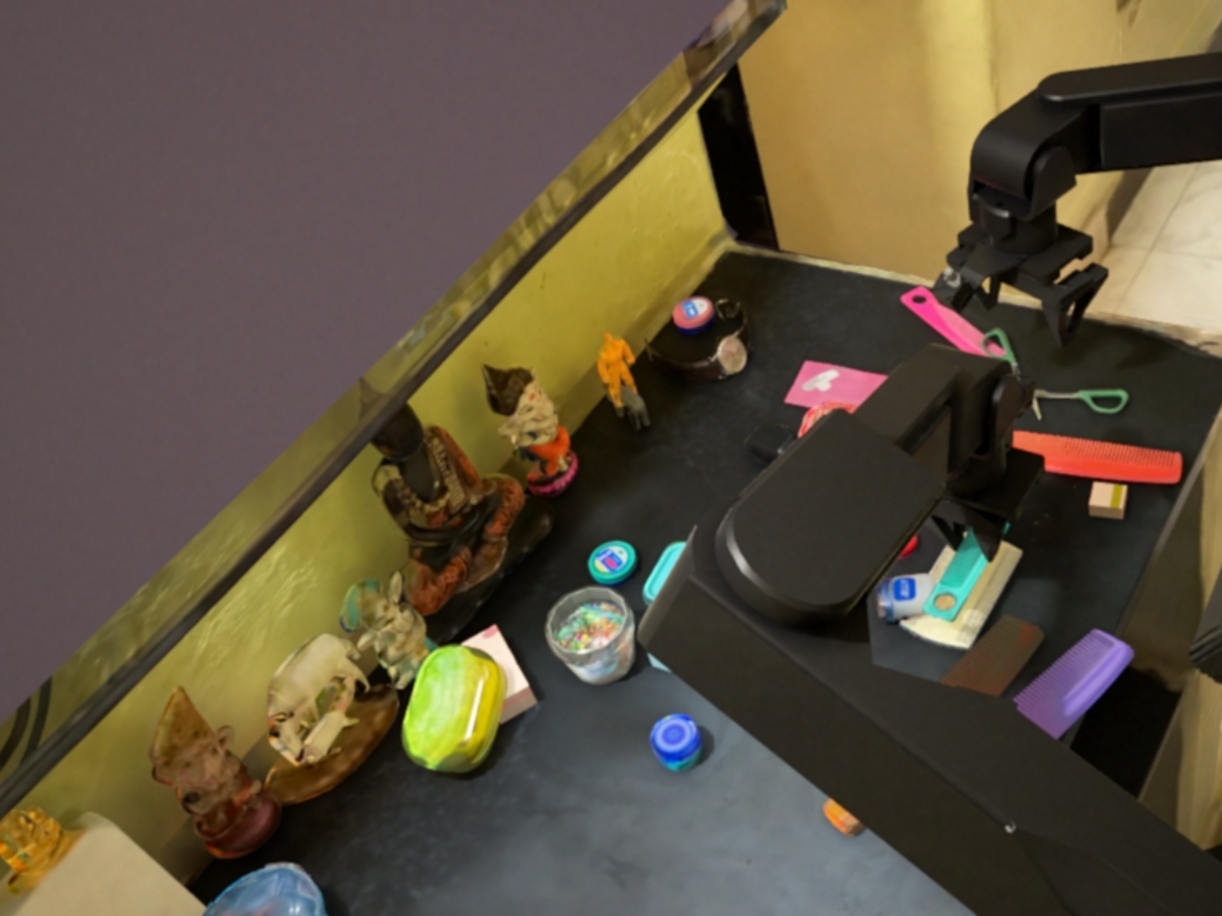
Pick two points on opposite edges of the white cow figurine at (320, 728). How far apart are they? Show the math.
Actual size: about 10.7 cm
Opposite edges: (270, 678), (358, 766)
Apparent size = sqrt((358 - 270)^2 + (766 - 678)^2) = 124 px
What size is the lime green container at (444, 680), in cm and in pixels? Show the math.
Actual size: about 10.4 cm
Opposite edges: (433, 769), (468, 645)
Apparent size = sqrt((468 - 433)^2 + (769 - 645)^2) = 129 px
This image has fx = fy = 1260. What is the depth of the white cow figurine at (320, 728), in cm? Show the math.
Depth = focal length * actual size / apparent size = 1260 * 10.7 / 124 = 108.7 cm
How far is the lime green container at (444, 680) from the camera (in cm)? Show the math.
Depth = focal length * actual size / apparent size = 1260 * 10.4 / 129 = 101.6 cm
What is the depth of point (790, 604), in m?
0.621
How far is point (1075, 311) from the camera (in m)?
1.122
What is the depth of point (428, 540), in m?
1.120
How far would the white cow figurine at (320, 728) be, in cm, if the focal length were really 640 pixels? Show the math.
Depth = focal length * actual size / apparent size = 640 * 10.7 / 124 = 55.2 cm
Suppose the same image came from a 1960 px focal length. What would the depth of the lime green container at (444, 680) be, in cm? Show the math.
Depth = focal length * actual size / apparent size = 1960 * 10.4 / 129 = 158.0 cm
